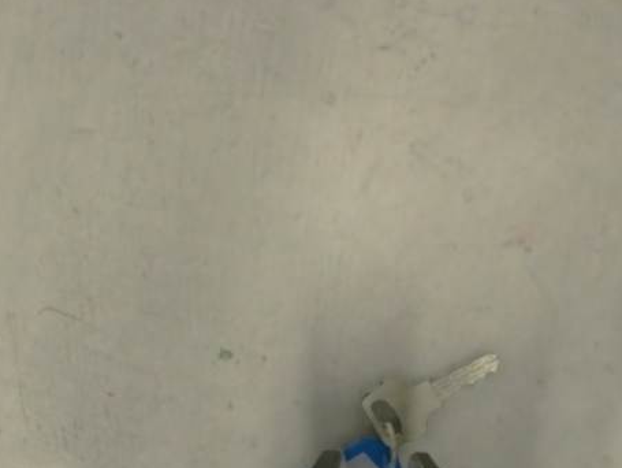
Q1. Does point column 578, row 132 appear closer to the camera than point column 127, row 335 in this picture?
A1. Yes.

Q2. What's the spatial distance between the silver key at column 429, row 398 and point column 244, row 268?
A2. Roughly 7.8 cm.

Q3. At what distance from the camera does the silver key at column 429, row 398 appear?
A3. Roughly 16.9 cm.

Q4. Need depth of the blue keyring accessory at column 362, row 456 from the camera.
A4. Roughly 17.4 cm.

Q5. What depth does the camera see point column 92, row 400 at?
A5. Roughly 18.7 cm.

